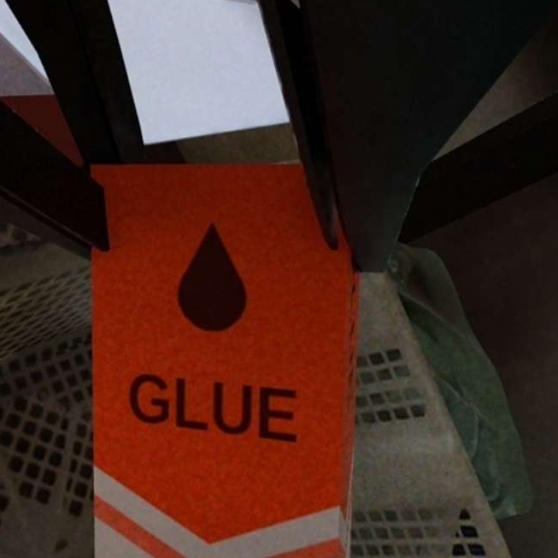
please estimate depth for pixel (103, 13)
Answer in cm. Roughly is fine. Digits only. -> 8
How far off is pixel (497, 549) from whoever took this picture (cm)? Roughly is fine. Digits only. -> 45
Of the two, pixel (492, 255) and pixel (133, 128), which is closest to the camera? -> pixel (133, 128)
Quick check: how far is pixel (417, 155) from pixel (103, 13) (cm)? Roughly is fine. Digits only. -> 6
Distance from camera: which is greater, pixel (537, 143) or pixel (265, 535)? -> pixel (537, 143)
